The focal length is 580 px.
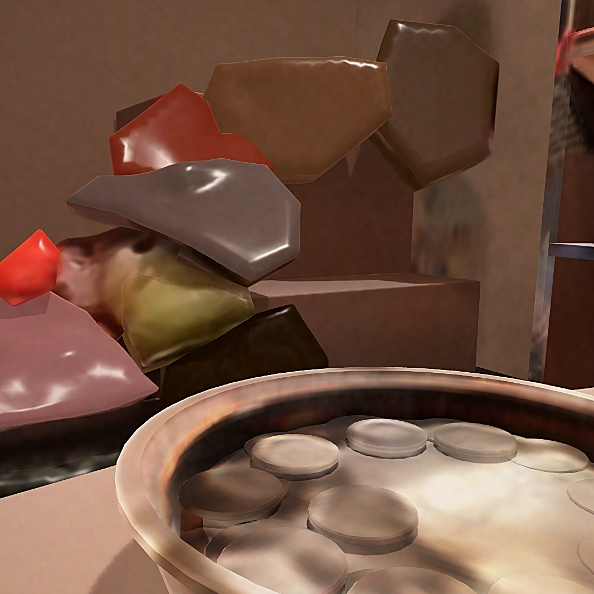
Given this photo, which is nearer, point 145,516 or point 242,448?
point 145,516

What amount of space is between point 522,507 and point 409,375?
0.08m

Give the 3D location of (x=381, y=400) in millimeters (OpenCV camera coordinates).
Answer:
(31, 38, 210)

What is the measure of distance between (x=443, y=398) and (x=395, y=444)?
1.76 inches

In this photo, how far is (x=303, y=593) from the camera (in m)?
0.10

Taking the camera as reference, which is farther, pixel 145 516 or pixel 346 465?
pixel 346 465

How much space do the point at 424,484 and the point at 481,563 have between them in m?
0.04

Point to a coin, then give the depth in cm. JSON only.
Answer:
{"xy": [354, 514], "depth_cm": 12.9}

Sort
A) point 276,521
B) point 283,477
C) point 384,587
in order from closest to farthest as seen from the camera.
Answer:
1. point 384,587
2. point 276,521
3. point 283,477

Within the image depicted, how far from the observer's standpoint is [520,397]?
0.643 ft

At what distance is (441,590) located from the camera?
10.2cm

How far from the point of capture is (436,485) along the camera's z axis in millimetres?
150

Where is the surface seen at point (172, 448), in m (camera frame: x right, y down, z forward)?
(-0.033, 0.040, 0.154)

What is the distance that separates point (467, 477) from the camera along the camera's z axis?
0.510 feet

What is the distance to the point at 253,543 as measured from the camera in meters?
0.12

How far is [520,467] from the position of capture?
0.531 feet

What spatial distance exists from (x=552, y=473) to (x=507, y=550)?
0.05 metres

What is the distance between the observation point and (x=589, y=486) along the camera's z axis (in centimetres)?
15.0
